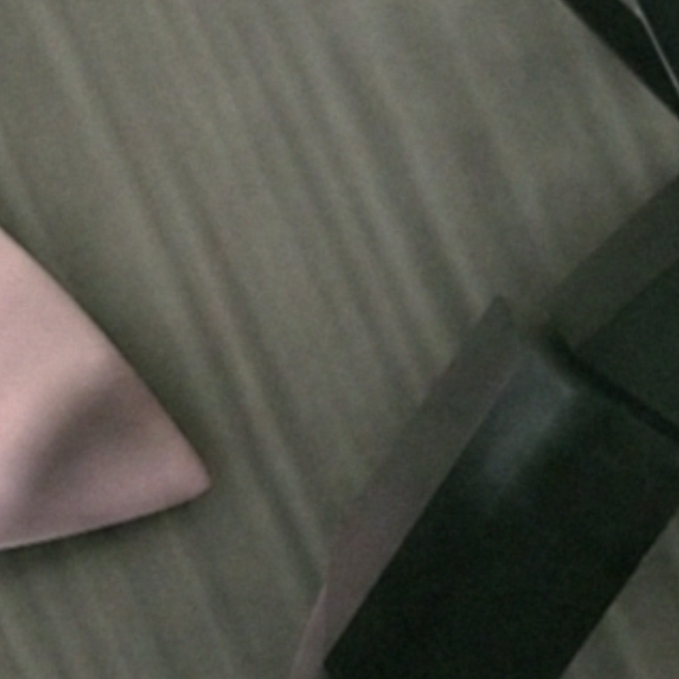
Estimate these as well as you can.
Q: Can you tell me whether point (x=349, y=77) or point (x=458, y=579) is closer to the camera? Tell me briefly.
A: Point (x=458, y=579), it seems.
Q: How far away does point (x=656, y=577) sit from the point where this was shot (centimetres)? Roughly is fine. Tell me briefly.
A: 15 centimetres from the camera.
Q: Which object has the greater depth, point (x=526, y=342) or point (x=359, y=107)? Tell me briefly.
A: That would be point (x=359, y=107).
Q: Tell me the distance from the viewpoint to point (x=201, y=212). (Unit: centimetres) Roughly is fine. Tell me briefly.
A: About 15 centimetres.
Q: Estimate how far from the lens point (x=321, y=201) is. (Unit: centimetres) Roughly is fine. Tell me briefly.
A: 15 centimetres, roughly.
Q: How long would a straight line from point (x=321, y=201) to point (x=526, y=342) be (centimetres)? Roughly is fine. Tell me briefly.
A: That's roughly 7 centimetres.
